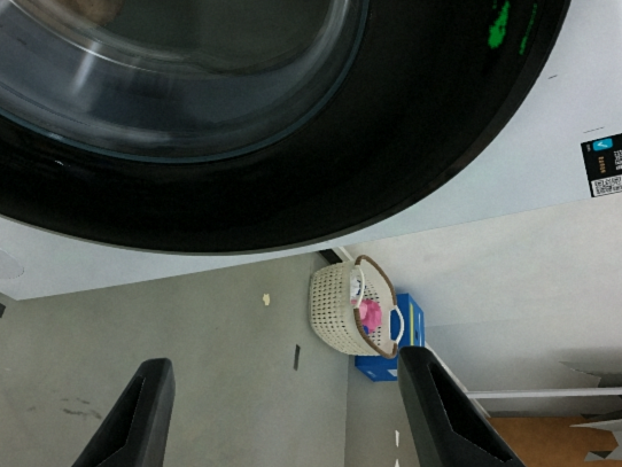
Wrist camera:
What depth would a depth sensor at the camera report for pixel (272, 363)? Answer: around 1.31 m
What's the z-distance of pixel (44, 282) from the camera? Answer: around 0.64 m
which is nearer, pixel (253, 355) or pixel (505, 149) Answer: pixel (505, 149)
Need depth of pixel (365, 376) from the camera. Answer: around 1.80 m
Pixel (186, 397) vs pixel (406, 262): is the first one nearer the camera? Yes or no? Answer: yes
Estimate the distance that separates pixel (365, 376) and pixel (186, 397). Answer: around 0.88 m
